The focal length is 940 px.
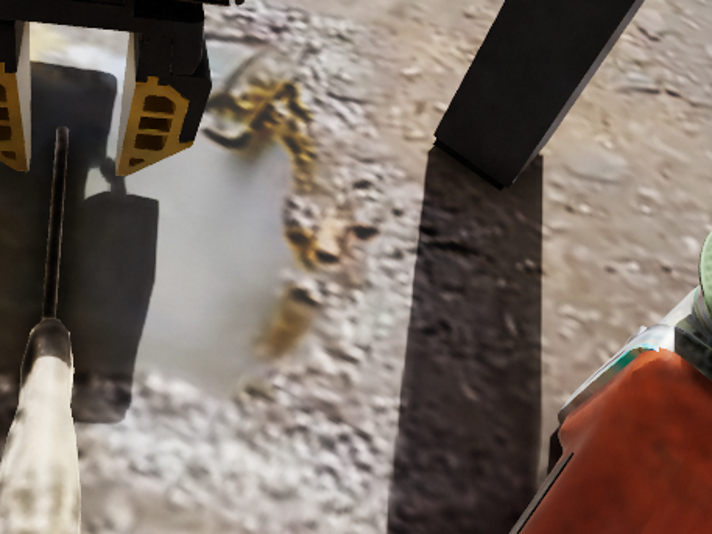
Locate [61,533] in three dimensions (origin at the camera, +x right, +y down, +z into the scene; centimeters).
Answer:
(-8.6, 7.8, 27.0)

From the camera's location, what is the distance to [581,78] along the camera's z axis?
0.374 m

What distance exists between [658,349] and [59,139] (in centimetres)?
23.8

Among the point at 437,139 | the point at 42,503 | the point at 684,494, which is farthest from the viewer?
the point at 437,139

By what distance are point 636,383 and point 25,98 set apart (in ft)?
0.759

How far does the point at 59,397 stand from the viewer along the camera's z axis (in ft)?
0.980

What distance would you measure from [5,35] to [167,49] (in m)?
0.050

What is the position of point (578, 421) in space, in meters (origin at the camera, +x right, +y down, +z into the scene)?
(0.078, 0.054, 0.338)

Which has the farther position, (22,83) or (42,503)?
(22,83)

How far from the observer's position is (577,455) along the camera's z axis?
1.021ft

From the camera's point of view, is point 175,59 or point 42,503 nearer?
point 42,503

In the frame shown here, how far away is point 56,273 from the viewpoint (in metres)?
0.335

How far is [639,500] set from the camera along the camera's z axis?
0.287 metres

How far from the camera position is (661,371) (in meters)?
0.307

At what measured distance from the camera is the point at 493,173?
0.428 metres

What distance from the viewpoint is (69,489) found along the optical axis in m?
0.279

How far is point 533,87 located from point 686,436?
157 mm
